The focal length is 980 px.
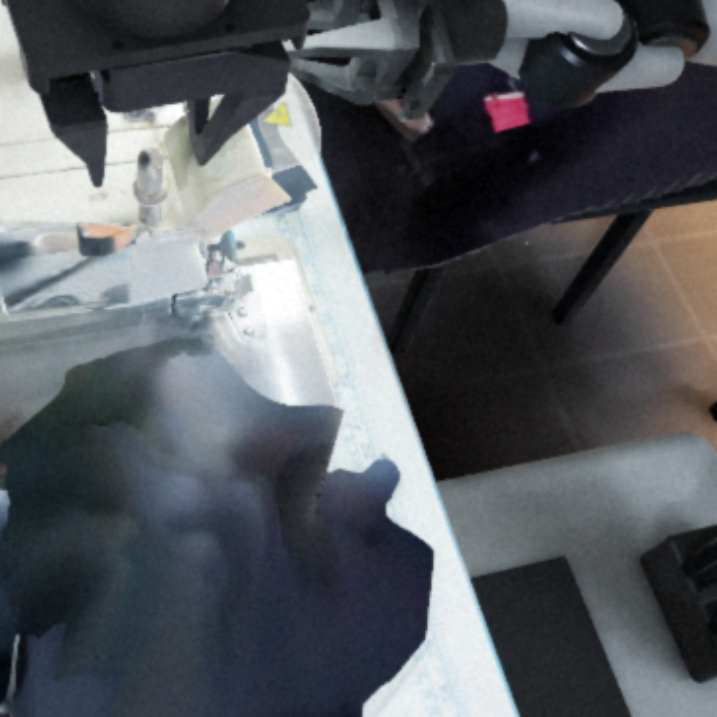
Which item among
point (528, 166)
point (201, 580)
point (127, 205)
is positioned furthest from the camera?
point (528, 166)

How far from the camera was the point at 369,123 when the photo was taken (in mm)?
1105

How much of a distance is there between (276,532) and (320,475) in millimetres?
45

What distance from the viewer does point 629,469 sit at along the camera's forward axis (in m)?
1.349

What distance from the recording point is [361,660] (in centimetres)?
56.2

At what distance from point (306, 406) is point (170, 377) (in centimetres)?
7.6

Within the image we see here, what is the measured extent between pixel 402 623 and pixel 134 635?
6.83 inches

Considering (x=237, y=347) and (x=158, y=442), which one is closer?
(x=158, y=442)

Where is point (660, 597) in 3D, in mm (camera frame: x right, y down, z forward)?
(366, 290, 1252)

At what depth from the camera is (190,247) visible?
468mm

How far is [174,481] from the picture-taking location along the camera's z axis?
0.486 meters

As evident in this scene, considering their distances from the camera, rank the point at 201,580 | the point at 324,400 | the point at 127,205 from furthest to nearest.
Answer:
the point at 324,400
the point at 201,580
the point at 127,205

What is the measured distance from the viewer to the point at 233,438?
51.3 cm

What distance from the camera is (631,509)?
4.335 feet

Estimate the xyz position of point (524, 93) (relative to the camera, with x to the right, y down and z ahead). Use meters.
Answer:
(0.193, -0.310, 1.148)

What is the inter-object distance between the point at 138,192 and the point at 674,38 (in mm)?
351

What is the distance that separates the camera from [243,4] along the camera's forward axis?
340 millimetres

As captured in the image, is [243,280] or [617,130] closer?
[243,280]

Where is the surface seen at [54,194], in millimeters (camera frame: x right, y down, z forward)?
(-144, -78, 450)

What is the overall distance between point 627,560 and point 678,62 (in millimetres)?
819

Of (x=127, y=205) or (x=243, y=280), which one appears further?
(x=243, y=280)

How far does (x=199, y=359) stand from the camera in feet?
1.763

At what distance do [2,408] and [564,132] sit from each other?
86.4 cm
